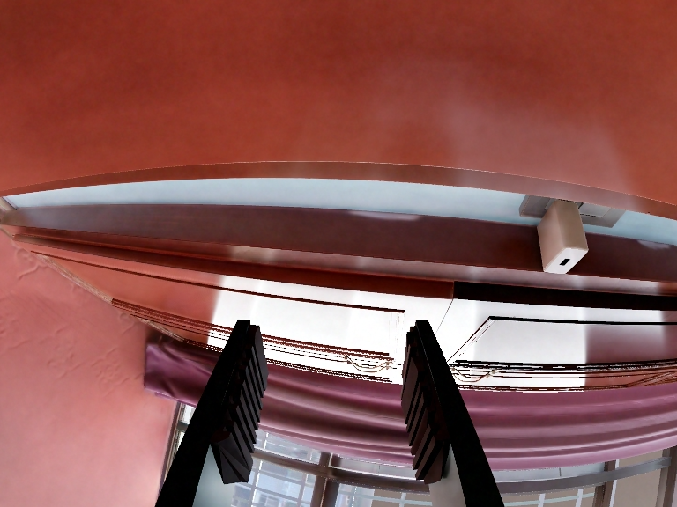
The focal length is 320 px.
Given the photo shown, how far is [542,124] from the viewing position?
12.8 cm

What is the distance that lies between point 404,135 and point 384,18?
0.066 meters

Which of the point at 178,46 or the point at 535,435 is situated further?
the point at 535,435

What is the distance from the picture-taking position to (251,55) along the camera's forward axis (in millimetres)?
128

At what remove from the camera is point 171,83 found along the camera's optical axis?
0.475 feet

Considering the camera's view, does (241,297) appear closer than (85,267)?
Yes

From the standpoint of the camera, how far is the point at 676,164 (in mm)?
109

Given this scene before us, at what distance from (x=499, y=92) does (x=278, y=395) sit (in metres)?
1.185

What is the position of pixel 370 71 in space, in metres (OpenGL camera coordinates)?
(0.015, 0.082, -0.128)

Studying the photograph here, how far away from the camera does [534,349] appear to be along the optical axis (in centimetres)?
49.5

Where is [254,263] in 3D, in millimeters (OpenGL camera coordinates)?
(-100, -12, -370)

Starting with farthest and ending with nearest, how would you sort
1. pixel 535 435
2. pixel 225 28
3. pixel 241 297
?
pixel 535 435
pixel 241 297
pixel 225 28

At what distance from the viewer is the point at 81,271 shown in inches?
24.78

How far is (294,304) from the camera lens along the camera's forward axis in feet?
1.508

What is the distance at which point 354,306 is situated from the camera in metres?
0.375

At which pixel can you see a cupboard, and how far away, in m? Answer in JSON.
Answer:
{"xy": [338, 320], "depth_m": 0.494}

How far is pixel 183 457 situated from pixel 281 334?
0.653m

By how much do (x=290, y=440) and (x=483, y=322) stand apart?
111.0 cm

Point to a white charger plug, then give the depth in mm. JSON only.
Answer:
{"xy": [569, 241], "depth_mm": 224}
